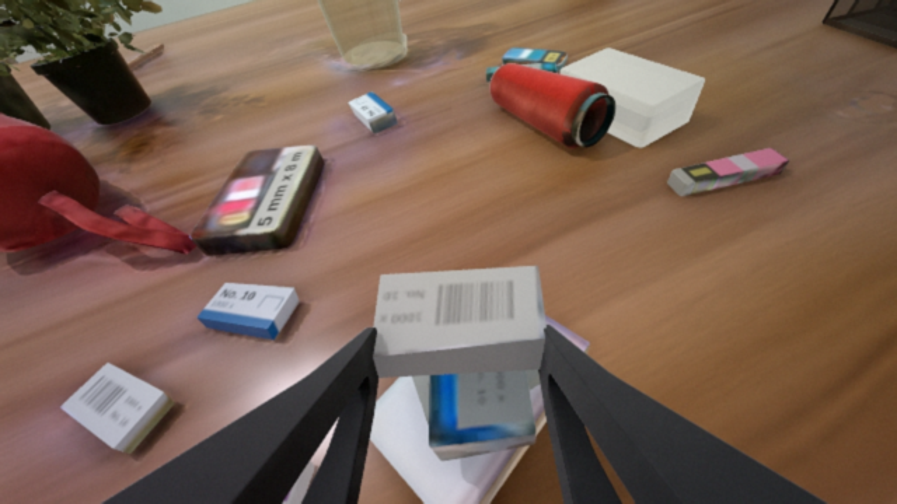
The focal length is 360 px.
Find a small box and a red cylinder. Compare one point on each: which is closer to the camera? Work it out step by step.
Small box: pixel (421, 324), depth: about 11.2 cm
Red cylinder: pixel (589, 104), depth: about 26.8 cm
Compare the depths: 11.2 < 26.8
Closer: small box
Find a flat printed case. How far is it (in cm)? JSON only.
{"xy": [268, 203], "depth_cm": 28.0}
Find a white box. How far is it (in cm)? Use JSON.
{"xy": [658, 88], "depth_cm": 28.0}
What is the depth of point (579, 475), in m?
0.087
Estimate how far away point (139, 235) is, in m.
0.265
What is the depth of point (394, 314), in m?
0.116
